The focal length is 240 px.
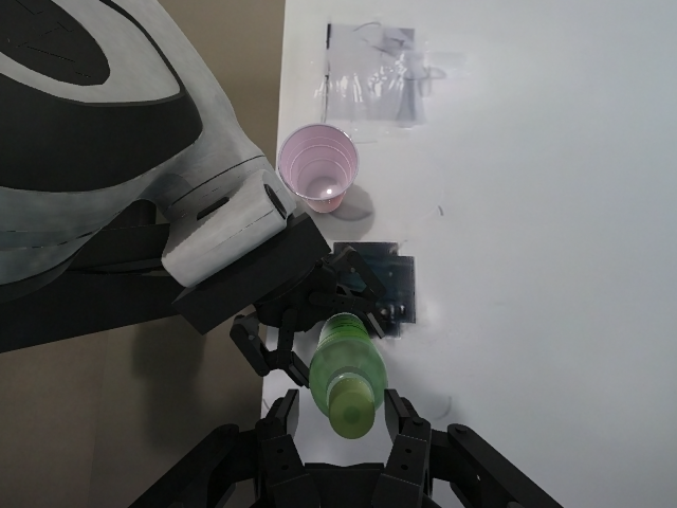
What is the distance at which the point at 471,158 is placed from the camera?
1.290ft

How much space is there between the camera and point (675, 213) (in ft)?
1.257

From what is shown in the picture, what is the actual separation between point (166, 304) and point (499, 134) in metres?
1.022

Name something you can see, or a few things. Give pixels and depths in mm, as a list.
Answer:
- green bottle [335, 359]: 183 mm

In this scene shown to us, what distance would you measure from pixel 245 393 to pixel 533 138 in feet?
4.199

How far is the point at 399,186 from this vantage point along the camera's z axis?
38.8cm

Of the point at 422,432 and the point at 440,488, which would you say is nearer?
the point at 422,432

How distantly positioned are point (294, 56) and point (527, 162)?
0.425 m

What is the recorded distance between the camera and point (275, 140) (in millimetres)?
1198

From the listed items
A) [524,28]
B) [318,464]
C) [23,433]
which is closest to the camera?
[318,464]

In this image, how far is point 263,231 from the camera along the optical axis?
0.125 metres

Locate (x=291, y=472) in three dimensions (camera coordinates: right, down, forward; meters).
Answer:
(-0.016, 0.073, 0.081)

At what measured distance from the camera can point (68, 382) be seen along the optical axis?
107.7 cm

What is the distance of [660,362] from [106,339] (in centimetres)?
171.3

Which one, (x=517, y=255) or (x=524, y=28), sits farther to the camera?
(x=524, y=28)

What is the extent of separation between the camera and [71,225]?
0.102m

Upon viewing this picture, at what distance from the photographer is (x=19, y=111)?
70mm

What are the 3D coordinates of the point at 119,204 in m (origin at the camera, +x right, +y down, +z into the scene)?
(-0.098, -0.022, 0.108)
